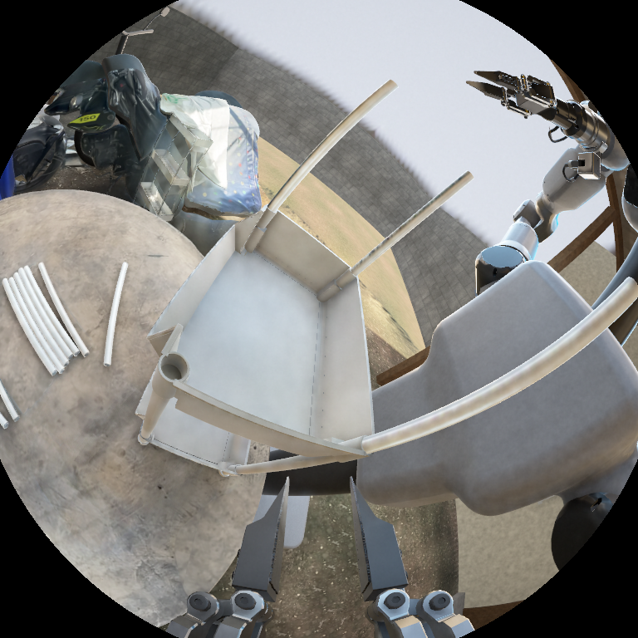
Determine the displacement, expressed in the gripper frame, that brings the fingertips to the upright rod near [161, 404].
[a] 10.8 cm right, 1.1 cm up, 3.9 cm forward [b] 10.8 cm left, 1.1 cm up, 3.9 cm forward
b
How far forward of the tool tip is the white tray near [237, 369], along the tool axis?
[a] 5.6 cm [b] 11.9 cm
b
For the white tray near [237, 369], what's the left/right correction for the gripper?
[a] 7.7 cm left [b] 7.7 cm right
a
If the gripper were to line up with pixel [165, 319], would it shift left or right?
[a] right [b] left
b
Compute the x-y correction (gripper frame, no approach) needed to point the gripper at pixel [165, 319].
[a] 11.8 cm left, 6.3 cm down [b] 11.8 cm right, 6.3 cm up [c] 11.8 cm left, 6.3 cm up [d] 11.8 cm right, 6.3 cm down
c
